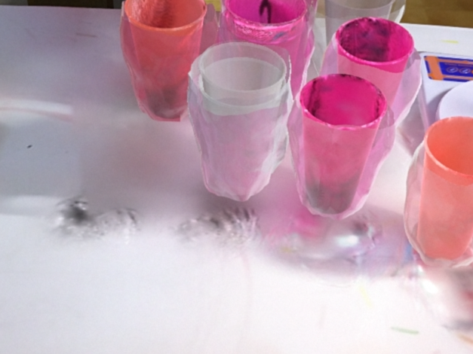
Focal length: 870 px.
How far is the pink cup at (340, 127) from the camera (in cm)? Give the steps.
Real span ≈ 13.0 cm
Edges: (340, 74), (340, 220)
Apparent span = 220 - 74 = 146 px
Distance = focal length × real span / apparent span = 870 × 13.0 / 146 = 77.5 cm
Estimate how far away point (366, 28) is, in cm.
83.1
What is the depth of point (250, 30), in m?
0.78
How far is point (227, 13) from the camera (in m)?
0.81
